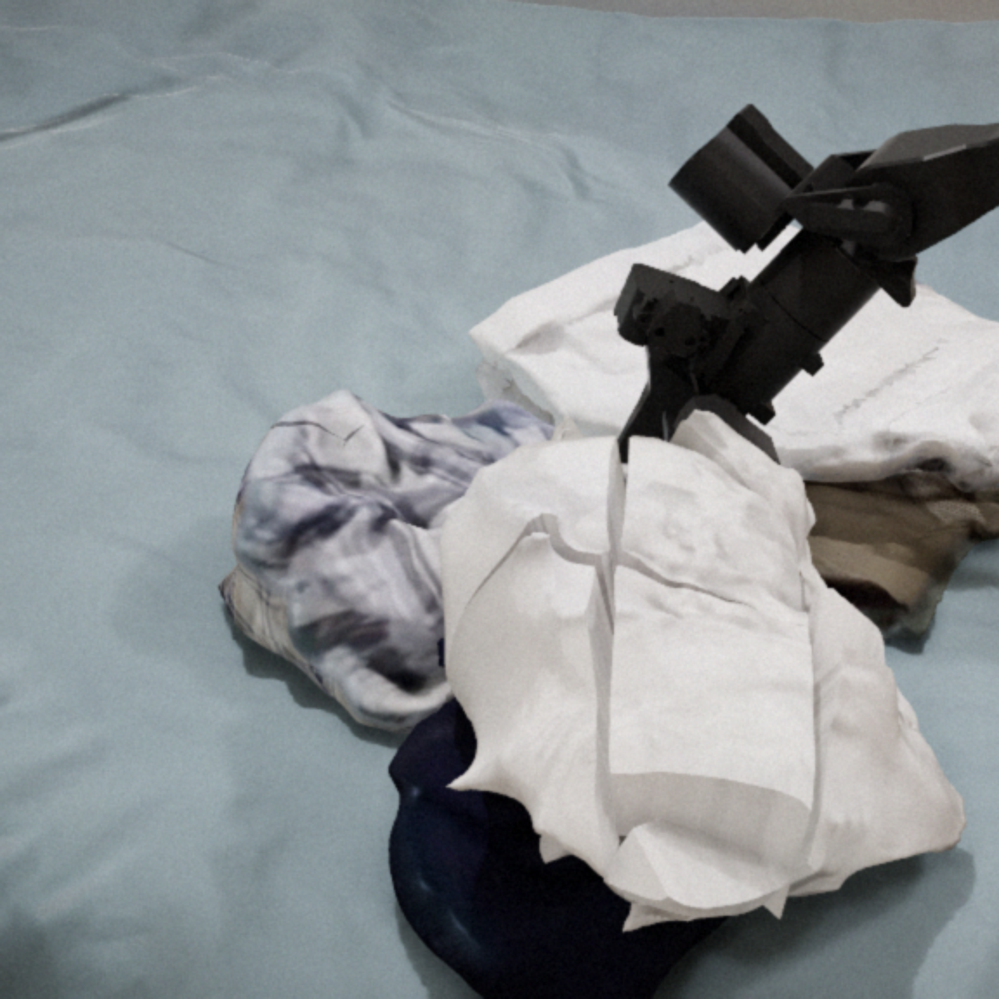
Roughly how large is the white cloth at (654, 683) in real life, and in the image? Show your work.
Actual size: about 21.2 cm
Edges: (445, 787), (837, 593)
Size in pixels = sqrt((837 - 445)^2 + (787 - 593)^2) = 437 px
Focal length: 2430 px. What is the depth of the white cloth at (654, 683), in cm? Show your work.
Distance = focal length * actual size / size in pixels = 2430 * 21.2 / 437 = 117.9 cm
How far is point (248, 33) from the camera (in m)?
2.249
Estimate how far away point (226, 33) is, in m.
2.262
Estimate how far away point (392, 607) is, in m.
1.270
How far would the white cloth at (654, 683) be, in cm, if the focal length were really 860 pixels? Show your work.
Distance = focal length * actual size / size in pixels = 860 * 21.2 / 437 = 41.7 cm
